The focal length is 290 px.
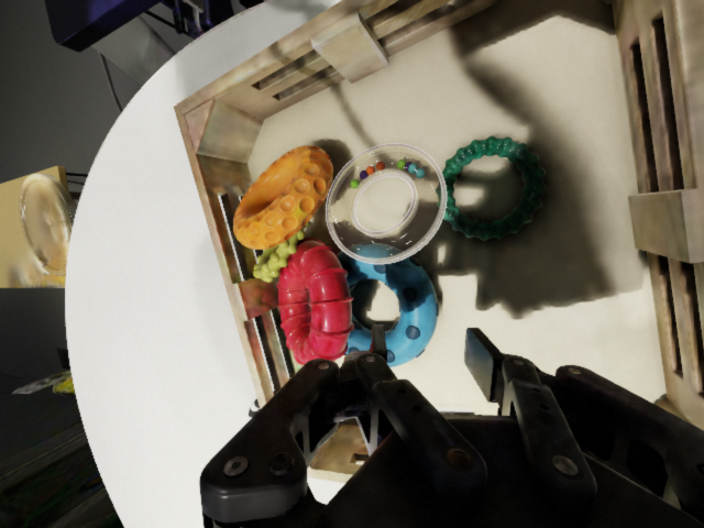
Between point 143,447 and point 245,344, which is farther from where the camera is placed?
point 143,447

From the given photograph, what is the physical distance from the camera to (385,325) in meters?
0.235

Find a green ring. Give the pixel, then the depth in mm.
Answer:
(532, 178), 164 mm

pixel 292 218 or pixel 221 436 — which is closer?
pixel 292 218

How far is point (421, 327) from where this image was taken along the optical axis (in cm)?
19.4

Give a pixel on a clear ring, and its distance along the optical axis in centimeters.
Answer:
(348, 179), 19.8 centimeters

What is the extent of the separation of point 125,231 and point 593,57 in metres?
0.467

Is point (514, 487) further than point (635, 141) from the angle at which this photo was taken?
No

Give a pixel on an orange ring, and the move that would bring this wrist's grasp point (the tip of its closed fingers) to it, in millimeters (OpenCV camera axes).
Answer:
[275,201], offset (-90, -81, 20)

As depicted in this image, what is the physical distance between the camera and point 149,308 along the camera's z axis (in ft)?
1.232

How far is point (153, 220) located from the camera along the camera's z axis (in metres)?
0.341

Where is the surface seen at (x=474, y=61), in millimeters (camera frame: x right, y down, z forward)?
(78, -127, 176)

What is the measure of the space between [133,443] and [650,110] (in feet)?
2.189

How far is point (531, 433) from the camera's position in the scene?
0.071 metres

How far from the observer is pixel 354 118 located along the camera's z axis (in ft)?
0.710

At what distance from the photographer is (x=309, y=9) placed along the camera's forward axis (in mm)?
220

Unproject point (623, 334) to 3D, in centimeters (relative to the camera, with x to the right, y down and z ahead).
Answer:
(16.7, 4.4, 16.6)

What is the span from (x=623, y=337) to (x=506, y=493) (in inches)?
6.59

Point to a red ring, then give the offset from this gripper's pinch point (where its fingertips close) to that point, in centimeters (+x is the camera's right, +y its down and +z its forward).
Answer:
(312, 271), offset (-6.7, -3.8, 2.4)

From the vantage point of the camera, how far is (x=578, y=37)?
0.153 m

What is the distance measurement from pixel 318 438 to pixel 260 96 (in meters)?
0.222
